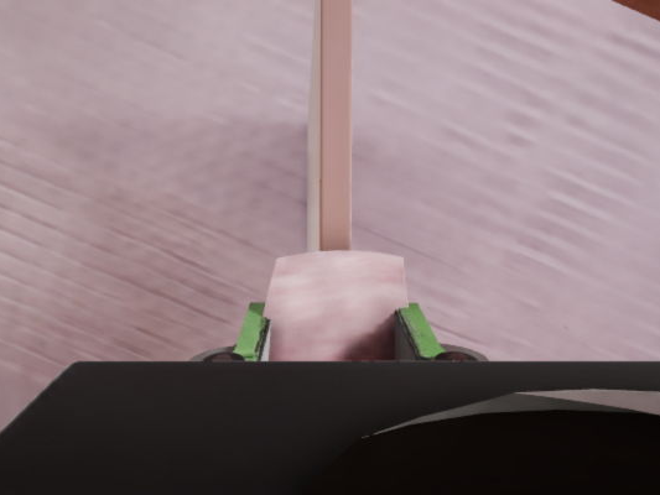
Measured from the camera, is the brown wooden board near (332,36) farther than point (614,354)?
no

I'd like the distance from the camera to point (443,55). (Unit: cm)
50 cm

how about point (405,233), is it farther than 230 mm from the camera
yes

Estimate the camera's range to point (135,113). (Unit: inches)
20 in

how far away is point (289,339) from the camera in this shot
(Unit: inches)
6 in

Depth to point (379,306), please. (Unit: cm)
15 cm

